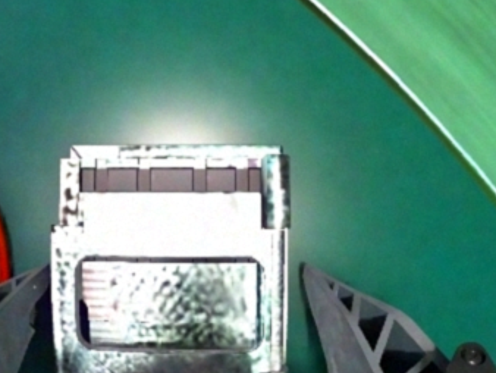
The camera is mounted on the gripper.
How far should the end effector advance along its axis to be level with the spot at x=462, y=110 (centimetres)?
4.2 centimeters
Along the approach direction, how far is the spot at x=418, y=137 past the fingertips (centimetres)?
3.5 centimeters
How do I reposition the tool tip sideways and up or down so it's aimed at the spot at x=418, y=137 (centimetres)?
right: 9.1 centimeters, up: 3.4 centimeters
If the gripper were to line up with the spot at x=462, y=110, would it shift left or right?
right
